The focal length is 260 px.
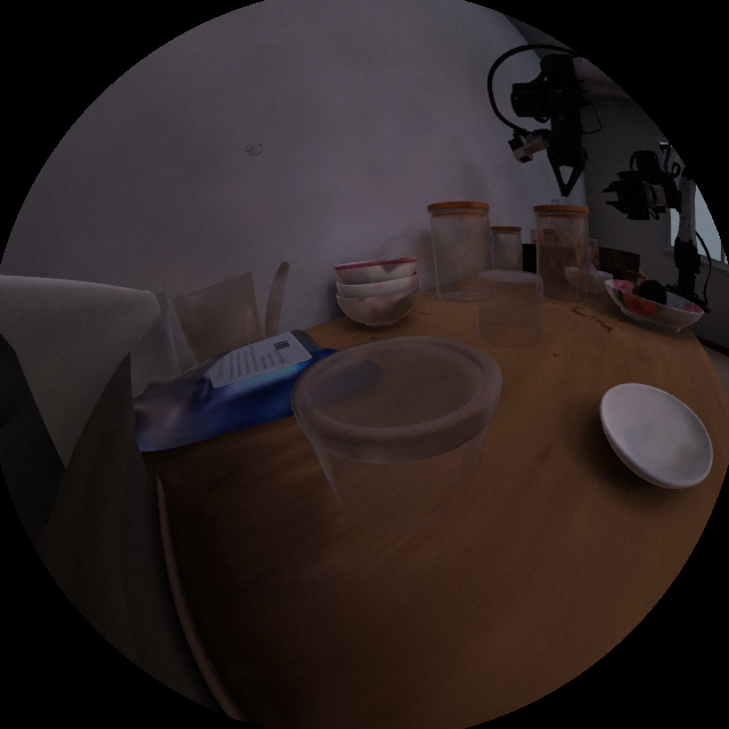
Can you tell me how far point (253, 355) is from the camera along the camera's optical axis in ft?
0.603

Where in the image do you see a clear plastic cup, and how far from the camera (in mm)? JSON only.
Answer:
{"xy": [408, 469], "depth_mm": 64}

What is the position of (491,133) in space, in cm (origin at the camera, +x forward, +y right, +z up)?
(50.4, 38.9, 70.6)

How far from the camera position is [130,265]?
201 mm

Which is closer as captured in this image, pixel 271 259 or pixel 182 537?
pixel 182 537

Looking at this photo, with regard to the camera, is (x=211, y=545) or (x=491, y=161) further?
(x=491, y=161)

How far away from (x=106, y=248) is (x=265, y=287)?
225 millimetres

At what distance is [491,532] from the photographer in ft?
0.273

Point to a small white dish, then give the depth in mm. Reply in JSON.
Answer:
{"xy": [644, 424], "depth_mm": 90}

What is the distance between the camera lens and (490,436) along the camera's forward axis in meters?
0.133

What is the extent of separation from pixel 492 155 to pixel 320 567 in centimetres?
92.3

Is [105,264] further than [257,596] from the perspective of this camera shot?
Yes

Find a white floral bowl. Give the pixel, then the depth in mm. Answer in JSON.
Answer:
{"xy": [653, 319], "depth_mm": 196}

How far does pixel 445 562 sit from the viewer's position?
0.252ft

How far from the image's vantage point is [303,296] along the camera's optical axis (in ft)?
1.163

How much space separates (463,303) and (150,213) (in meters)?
0.451

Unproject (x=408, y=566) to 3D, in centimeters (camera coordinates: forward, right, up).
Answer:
(7.8, 1.7, -7.8)

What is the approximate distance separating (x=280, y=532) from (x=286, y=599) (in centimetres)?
3.4

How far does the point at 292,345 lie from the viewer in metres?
0.189

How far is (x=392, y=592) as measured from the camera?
0.227ft
